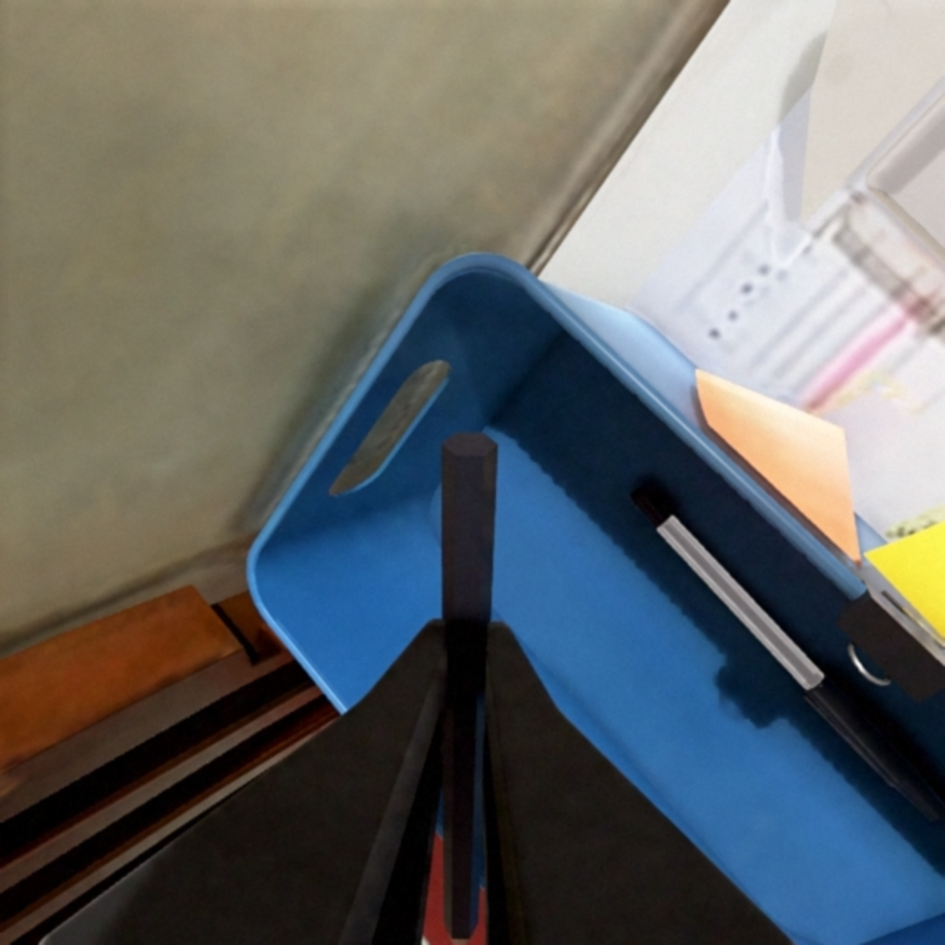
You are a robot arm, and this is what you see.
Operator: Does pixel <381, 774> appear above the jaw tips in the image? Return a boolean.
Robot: False.
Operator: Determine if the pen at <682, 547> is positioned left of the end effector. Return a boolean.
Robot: False
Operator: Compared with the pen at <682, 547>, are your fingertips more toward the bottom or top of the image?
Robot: The fingertips are nearer the bottom of the image than the pen at <682, 547>.
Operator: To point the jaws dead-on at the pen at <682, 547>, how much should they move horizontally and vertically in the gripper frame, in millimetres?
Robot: Move the gripper 74 mm to the right and 61 mm down.
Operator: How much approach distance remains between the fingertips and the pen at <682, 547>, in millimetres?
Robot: About 129 mm, forward only.
